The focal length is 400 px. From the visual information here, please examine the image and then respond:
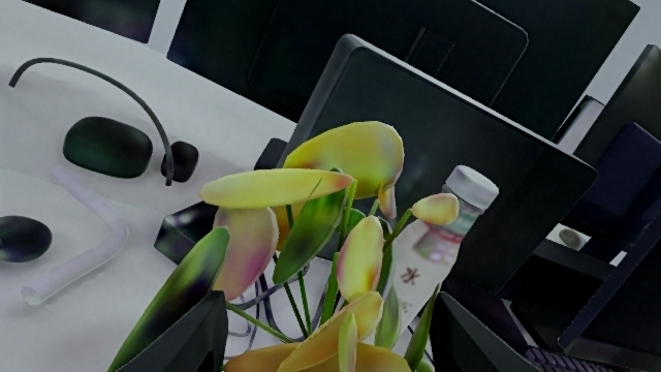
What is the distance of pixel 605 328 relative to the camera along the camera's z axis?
1.121 feet

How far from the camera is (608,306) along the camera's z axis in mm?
329

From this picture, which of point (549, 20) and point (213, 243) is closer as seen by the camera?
point (213, 243)

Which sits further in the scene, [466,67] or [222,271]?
[466,67]

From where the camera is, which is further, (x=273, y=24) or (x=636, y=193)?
(x=636, y=193)

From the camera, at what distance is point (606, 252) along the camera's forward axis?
80.2cm

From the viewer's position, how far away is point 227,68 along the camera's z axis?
0.58 metres

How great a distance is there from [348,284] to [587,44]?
2.119 ft

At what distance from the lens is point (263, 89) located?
0.58m

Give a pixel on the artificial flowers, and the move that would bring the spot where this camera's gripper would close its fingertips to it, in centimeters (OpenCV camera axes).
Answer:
(328,185), offset (0.0, -3.4, 0.3)

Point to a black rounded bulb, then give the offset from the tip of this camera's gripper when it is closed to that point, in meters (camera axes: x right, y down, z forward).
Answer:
(25,247), offset (-0.218, 0.011, 0.176)

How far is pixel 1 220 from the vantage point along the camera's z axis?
11.45 inches

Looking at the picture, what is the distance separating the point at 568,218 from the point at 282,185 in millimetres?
802

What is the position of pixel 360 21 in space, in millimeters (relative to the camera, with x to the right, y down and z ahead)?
(42, -227, 549)

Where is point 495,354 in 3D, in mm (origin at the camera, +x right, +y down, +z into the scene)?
(31, 32, 75)

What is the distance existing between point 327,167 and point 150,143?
401 millimetres

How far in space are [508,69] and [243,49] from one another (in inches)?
15.00

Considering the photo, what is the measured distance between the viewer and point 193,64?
1.893ft

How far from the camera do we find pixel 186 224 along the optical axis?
36.8 centimetres
